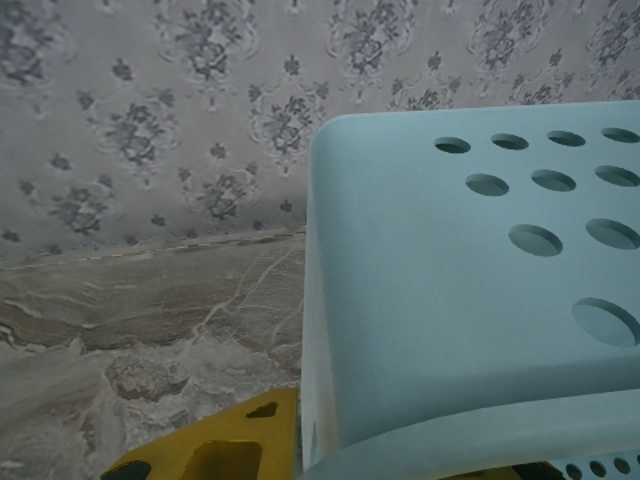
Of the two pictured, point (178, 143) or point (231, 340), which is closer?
point (231, 340)

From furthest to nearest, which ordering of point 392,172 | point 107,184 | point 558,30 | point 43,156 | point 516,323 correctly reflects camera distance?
point 558,30, point 107,184, point 43,156, point 392,172, point 516,323

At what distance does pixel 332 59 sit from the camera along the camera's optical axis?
0.291 metres

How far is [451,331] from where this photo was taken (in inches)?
2.07

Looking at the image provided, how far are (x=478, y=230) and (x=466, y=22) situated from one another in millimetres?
297

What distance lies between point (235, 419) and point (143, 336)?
23.6 centimetres

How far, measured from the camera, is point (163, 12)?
0.239 metres

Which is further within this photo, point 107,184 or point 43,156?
point 107,184

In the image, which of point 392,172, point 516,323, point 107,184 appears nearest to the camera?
point 516,323

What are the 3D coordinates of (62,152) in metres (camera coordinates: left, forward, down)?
(0.189, 0.276, -0.064)

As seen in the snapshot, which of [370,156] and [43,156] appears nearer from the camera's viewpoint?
[370,156]

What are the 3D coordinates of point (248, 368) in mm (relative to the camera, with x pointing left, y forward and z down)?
(49, 263, 87)

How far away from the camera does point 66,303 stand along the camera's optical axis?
28.5 cm

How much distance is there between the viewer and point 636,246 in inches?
2.73

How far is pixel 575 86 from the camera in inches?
14.85

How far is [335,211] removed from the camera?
0.079 m

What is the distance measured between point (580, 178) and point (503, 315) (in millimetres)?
46

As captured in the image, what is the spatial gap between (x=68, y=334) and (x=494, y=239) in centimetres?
29.5

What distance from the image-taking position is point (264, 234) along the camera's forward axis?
37.2 cm

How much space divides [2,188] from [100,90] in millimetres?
113

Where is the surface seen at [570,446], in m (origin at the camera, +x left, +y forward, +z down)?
(-0.023, 0.038, 0.019)

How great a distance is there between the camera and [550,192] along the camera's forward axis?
0.257ft
